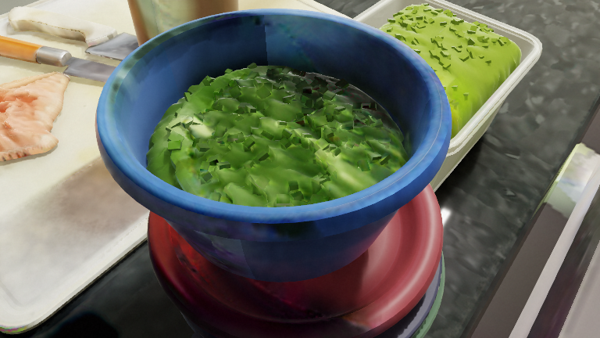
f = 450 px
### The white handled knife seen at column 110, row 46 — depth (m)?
0.537 m

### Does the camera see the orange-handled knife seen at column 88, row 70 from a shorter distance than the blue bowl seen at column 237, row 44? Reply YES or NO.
NO

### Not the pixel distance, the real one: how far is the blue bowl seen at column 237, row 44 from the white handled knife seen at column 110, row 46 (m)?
0.321 m

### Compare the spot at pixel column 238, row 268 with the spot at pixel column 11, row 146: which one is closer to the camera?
the spot at pixel column 238, row 268

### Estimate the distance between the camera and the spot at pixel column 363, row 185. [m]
0.221 m

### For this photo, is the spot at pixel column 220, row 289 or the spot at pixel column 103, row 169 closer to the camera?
the spot at pixel column 220, row 289

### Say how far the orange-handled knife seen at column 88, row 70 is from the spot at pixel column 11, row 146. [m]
0.130 m

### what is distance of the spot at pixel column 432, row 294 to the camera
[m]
0.261 m

